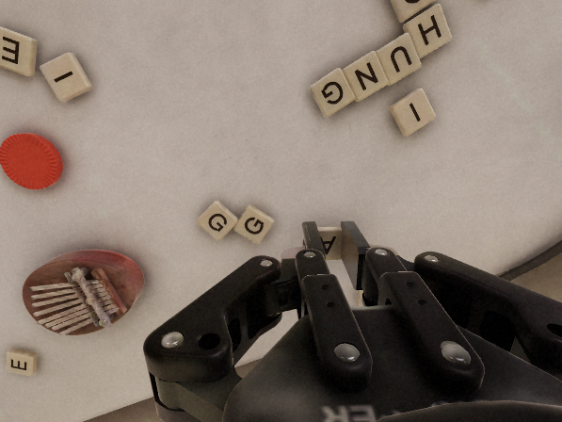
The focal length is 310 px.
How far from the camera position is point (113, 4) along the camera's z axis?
6.28 inches

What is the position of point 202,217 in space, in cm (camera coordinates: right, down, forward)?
(-4.8, 0.4, 19.1)

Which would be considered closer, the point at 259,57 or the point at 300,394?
the point at 300,394

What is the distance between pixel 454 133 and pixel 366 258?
4.23 inches

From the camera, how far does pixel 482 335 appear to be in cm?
10.9

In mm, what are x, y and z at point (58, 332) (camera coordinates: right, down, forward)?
(-144, 79, 200)

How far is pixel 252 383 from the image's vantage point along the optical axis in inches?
2.85

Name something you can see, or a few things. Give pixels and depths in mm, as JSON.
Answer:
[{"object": "brown kalimba", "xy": [55, 293], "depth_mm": 184}, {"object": "red disc", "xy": [26, 168], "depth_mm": 179}]

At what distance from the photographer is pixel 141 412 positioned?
0.975ft

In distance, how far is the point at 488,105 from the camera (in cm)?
17.8

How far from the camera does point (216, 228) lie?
19.4cm

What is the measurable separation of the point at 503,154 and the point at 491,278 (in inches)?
4.48

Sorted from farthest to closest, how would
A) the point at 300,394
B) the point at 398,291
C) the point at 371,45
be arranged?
the point at 371,45
the point at 398,291
the point at 300,394

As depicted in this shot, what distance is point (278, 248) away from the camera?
8.06 inches

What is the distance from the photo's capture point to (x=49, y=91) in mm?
172

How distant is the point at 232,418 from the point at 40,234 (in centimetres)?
19.8

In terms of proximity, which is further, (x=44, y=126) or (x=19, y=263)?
(x=19, y=263)

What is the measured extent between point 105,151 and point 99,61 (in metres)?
0.048
